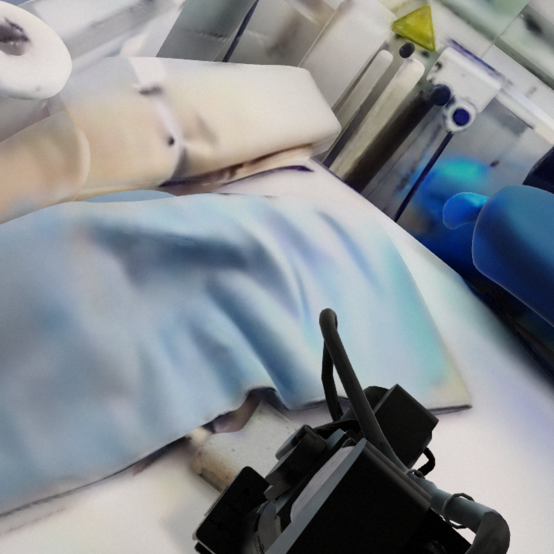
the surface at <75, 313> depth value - 84.5 centimetres
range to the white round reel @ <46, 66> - 87.3 centimetres
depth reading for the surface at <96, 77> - 100.4 centimetres
